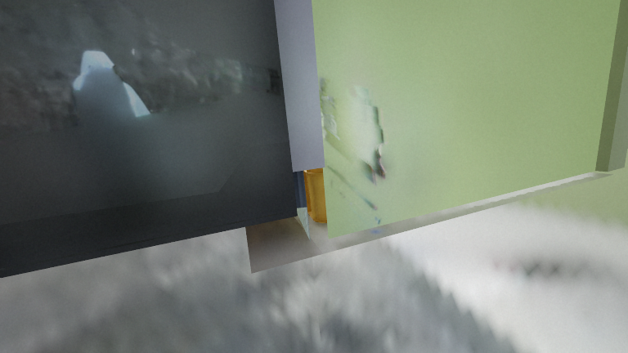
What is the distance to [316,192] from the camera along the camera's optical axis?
97.1 cm

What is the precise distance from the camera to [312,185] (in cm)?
98.3

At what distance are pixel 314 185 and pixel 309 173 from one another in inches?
2.28

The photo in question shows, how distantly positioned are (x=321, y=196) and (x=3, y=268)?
875mm

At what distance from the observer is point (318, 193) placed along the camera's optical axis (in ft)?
3.174

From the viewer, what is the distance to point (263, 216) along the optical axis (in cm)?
68.1

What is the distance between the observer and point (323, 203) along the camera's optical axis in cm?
97.5

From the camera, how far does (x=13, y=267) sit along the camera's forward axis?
19.61 inches

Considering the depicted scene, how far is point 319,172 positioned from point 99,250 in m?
0.703

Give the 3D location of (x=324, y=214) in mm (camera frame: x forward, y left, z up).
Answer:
(987, -45, -169)

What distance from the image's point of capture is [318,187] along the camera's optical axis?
3.149ft

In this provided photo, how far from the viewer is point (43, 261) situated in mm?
517

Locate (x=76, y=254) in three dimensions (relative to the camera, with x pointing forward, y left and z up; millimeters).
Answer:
(535, 572, -188)

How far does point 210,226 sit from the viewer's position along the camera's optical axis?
635 mm

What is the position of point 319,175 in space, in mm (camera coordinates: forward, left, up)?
(944, -23, 5)
